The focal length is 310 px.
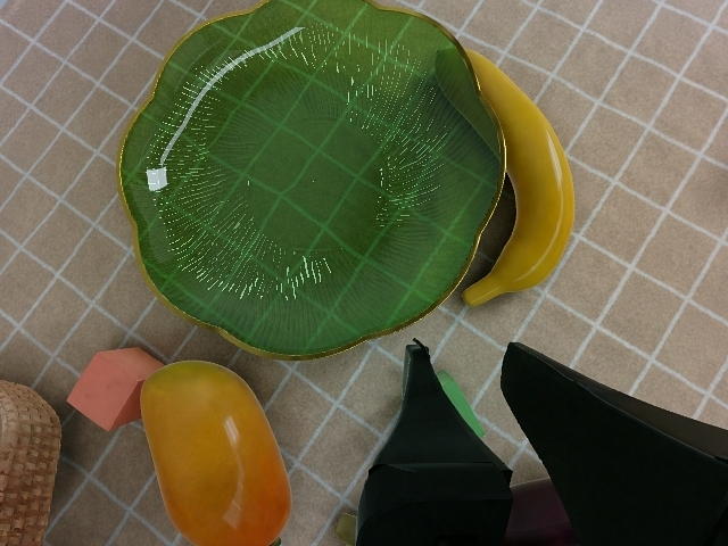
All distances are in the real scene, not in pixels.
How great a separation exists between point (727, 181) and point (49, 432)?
0.477 metres

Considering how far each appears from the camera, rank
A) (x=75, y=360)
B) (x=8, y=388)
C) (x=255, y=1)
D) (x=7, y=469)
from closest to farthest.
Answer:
(x=7, y=469) < (x=8, y=388) < (x=75, y=360) < (x=255, y=1)

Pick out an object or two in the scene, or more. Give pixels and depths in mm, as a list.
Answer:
- yellow banana (527, 170): 190 mm
- orange mango (233, 465): 161 mm
- red cube block (113, 383): 189 mm
- green plate (386, 142): 228 mm

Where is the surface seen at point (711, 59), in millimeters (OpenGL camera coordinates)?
(254, 156, -223)

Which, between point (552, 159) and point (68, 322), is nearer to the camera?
point (552, 159)

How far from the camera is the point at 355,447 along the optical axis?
8.18 inches

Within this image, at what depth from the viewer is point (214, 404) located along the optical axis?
0.560ft

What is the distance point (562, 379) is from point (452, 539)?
6.5 cm

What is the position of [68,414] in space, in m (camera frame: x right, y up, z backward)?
(-0.216, -0.104, -0.224)

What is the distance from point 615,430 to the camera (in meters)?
0.071

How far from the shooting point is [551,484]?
178 millimetres

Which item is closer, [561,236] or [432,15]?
[561,236]

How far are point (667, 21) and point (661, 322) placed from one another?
22.5 centimetres

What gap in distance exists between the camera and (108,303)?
233mm

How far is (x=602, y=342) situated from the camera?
20.6cm

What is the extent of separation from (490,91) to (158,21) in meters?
0.281

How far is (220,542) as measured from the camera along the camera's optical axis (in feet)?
0.514

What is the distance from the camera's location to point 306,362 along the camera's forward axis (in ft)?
0.714
